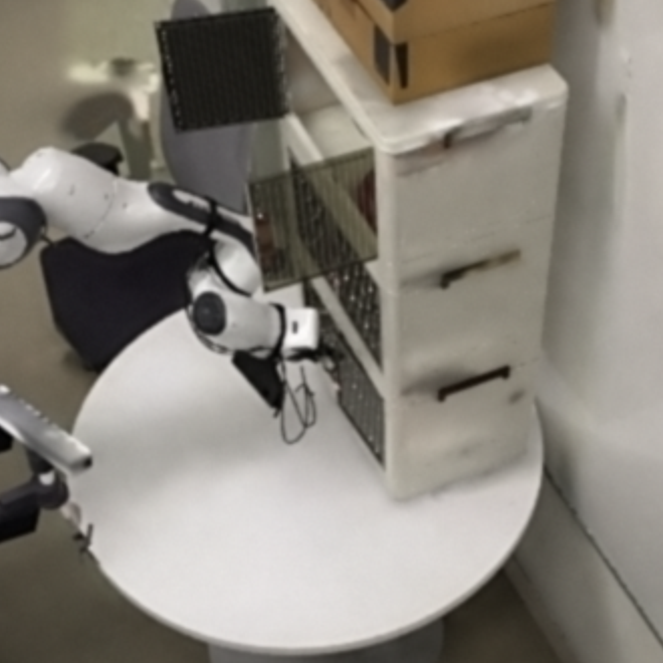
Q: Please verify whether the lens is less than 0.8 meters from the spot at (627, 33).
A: no
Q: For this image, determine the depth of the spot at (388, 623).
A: Roughly 2.15 meters.
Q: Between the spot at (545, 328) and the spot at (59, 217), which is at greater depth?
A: It's the spot at (545, 328).
